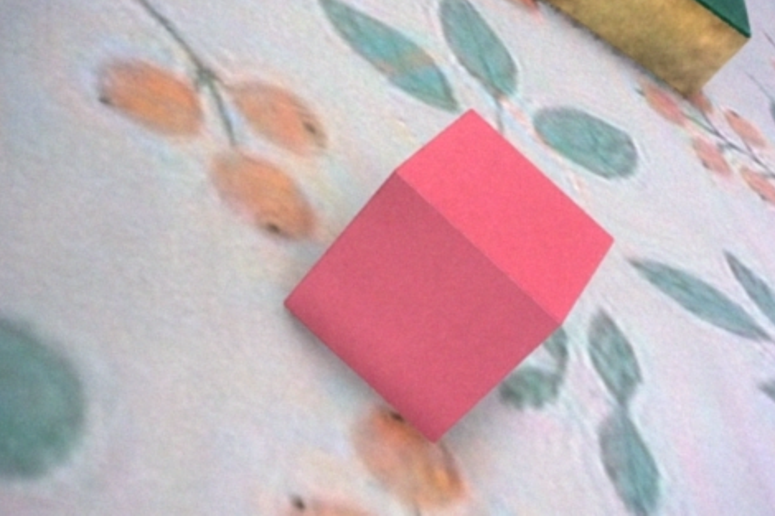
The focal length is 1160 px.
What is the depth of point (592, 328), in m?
0.251
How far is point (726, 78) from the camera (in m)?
0.426
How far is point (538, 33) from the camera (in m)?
0.349
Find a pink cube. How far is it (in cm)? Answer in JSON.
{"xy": [503, 234], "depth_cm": 18.2}
